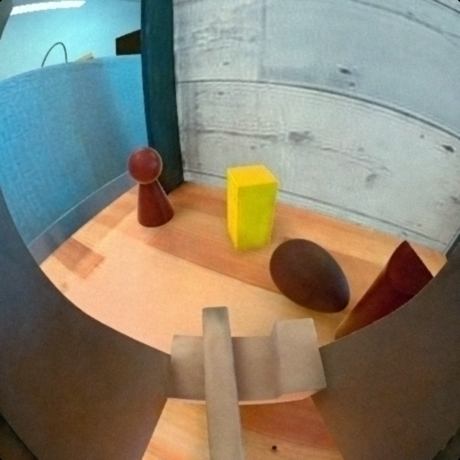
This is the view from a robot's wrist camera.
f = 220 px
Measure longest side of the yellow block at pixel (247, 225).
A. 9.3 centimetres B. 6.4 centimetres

B. 6.4 centimetres

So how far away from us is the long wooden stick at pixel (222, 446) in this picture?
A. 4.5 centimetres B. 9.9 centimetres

A. 4.5 centimetres

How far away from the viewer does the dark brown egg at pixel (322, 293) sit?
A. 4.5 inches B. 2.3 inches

A. 4.5 inches

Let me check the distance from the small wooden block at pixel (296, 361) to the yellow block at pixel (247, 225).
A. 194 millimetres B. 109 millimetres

B. 109 millimetres

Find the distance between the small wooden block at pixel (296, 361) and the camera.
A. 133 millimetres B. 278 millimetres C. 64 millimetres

C. 64 millimetres

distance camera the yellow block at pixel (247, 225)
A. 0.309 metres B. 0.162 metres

B. 0.162 metres

